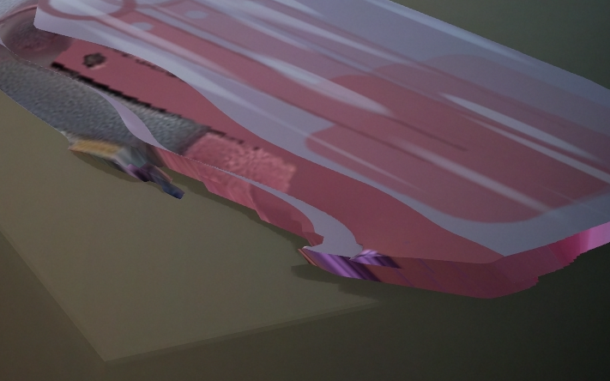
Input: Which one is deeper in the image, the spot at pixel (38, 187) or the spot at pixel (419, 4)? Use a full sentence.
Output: In terms of distance to the camera, between the spot at pixel (419, 4) and the spot at pixel (38, 187) the larger belongs to the spot at pixel (419, 4).
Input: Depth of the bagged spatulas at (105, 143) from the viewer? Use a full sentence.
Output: The bagged spatulas at (105, 143) sits 58.3cm from the camera.
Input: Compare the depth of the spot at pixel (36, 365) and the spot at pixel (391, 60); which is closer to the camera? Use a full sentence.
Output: Of the spot at pixel (36, 365) and the spot at pixel (391, 60), nearest the camera position is the spot at pixel (36, 365).
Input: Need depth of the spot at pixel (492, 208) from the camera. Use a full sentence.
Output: The range from the camera to the spot at pixel (492, 208) is 52.9cm.
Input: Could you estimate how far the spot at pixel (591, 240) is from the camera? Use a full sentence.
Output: The camera sees the spot at pixel (591, 240) at a depth of 52.3cm.
